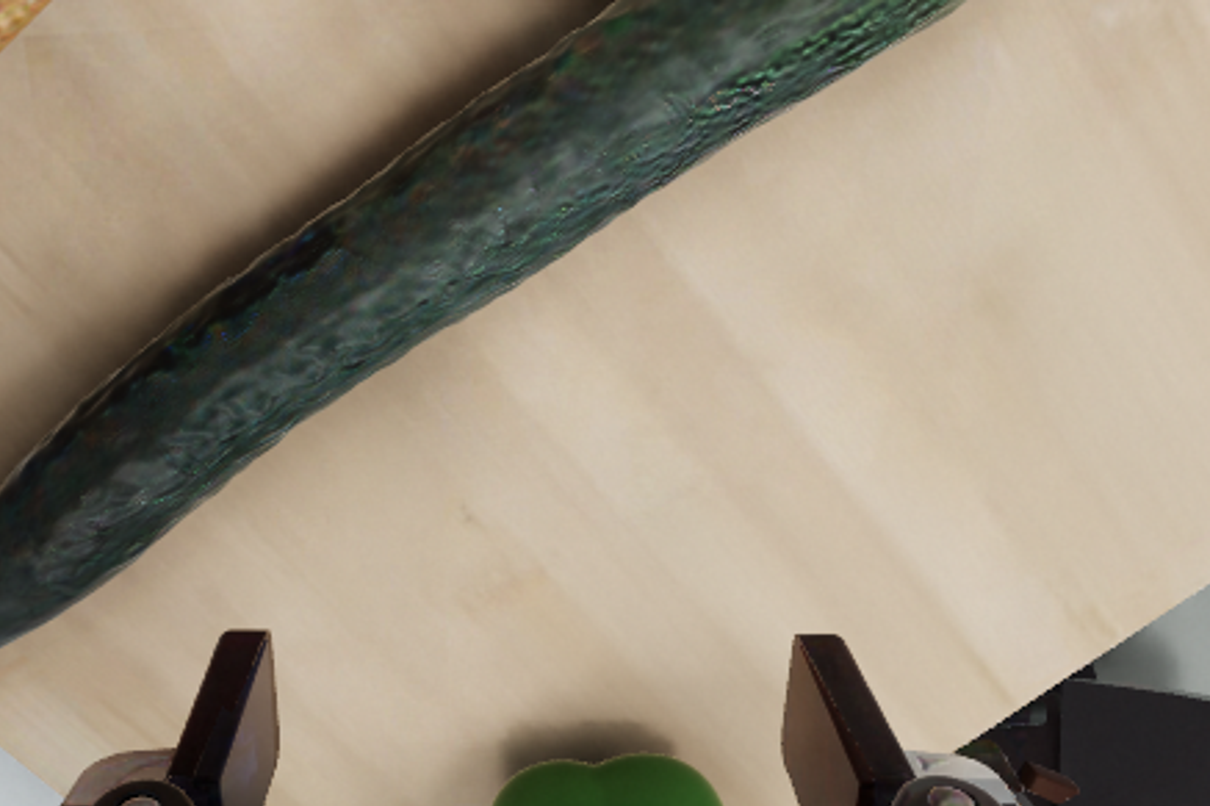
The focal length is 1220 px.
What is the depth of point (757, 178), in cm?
27.6
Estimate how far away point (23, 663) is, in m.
0.32
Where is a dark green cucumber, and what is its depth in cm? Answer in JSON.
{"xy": [555, 120], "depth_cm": 23.5}
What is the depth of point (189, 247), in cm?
27.5
